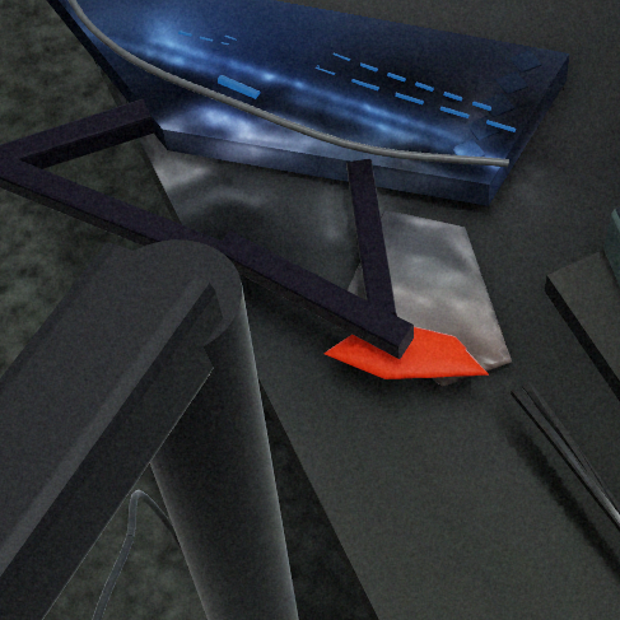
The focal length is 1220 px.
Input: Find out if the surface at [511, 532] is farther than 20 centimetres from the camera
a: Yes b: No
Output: a
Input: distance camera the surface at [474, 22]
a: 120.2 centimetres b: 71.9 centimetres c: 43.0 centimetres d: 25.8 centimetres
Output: b
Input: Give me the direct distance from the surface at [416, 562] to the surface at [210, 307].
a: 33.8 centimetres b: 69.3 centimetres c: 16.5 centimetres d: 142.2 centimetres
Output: a
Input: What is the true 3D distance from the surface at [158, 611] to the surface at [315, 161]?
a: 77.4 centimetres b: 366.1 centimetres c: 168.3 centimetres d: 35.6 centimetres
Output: a
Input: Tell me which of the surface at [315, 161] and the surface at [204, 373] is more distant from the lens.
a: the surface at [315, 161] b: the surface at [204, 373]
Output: a
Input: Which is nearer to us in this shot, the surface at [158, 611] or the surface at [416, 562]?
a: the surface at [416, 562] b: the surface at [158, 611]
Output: a
